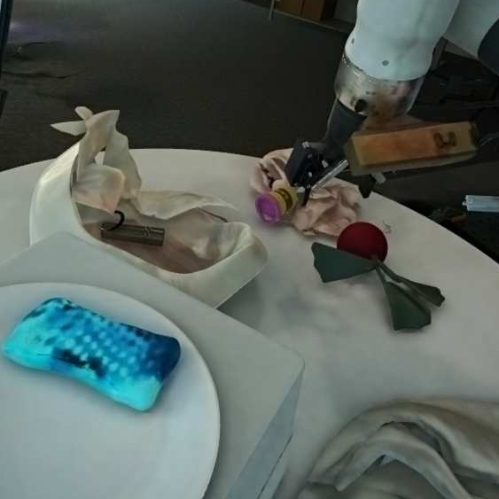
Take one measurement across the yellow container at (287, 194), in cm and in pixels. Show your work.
Physical size ~ 3.9 cm
Edge pixels: (279, 187), (290, 209)
Size in the image = sqrt((290 - 279)**2 + (209 - 187)**2) = 25 px
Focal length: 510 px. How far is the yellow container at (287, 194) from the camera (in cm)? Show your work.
Distance = focal length * physical size / size in the image = 510 * 3.9 / 25 = 79.6 cm
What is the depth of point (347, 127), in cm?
56.4
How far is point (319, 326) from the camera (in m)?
0.661
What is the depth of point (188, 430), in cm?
32.1
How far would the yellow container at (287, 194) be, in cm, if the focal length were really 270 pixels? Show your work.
Distance = focal length * physical size / size in the image = 270 * 3.9 / 25 = 42.1 cm
